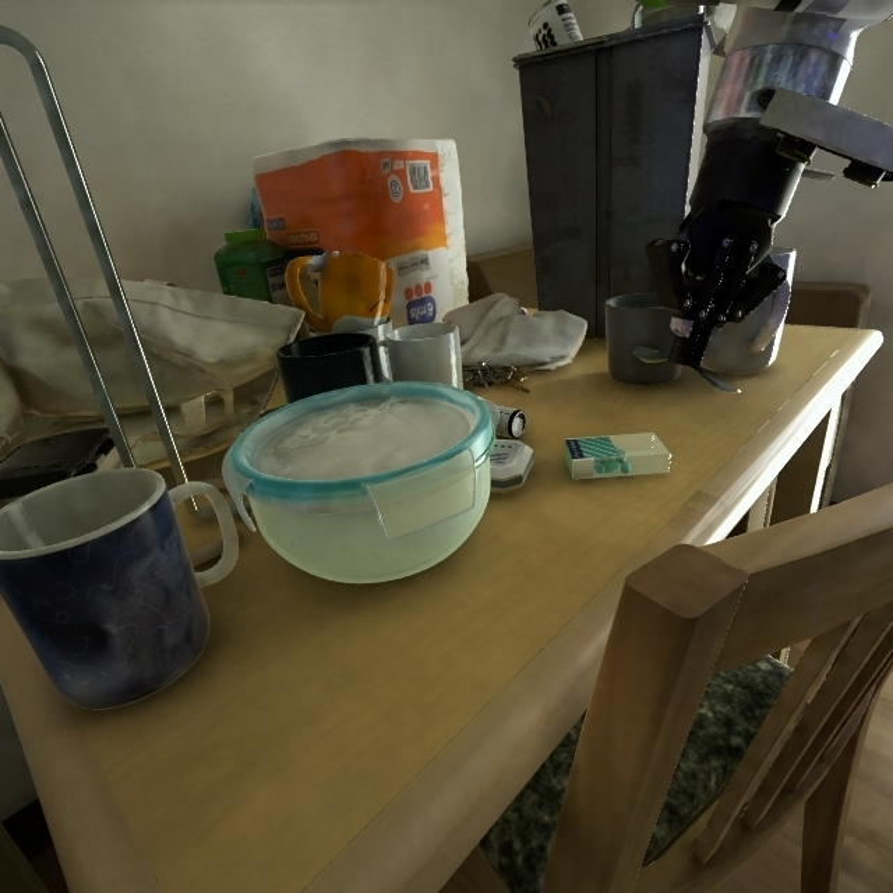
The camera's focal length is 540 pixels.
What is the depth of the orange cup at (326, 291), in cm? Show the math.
Physical size ≈ 11.6 cm
Edges: (287, 291), (392, 291)
Size in the image = 392 - 287 = 105 px
Distance = focal length × physical size / size in the image = 540 × 11.6 / 105 = 59.7 cm
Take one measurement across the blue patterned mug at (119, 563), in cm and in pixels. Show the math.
Physical size ≈ 11.6 cm
Edges: (89, 473), (161, 689)
Size in the image = √((161 - 89)² + (689 - 473)²) = 228 px
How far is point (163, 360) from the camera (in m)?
0.636
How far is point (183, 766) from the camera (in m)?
0.228
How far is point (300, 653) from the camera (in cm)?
28.1
